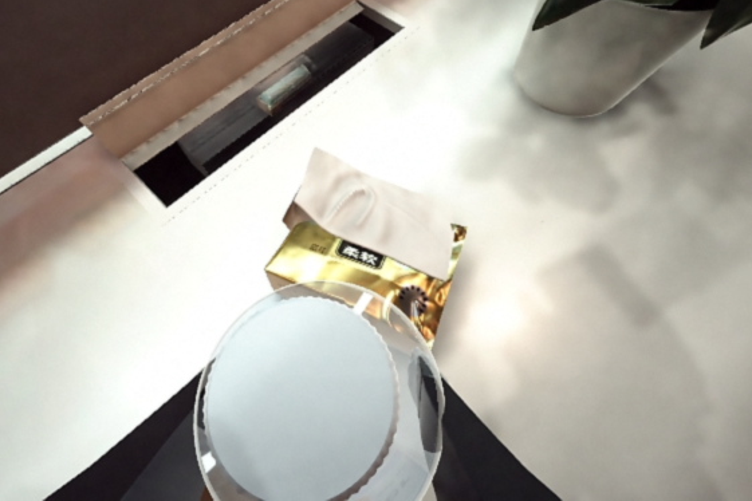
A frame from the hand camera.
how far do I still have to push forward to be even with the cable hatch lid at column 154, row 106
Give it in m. Around 0.300 meters.
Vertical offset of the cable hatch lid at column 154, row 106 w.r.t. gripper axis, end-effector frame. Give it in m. Up 0.047 meters.
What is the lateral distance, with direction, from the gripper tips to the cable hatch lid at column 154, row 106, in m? Left 0.196 meters.
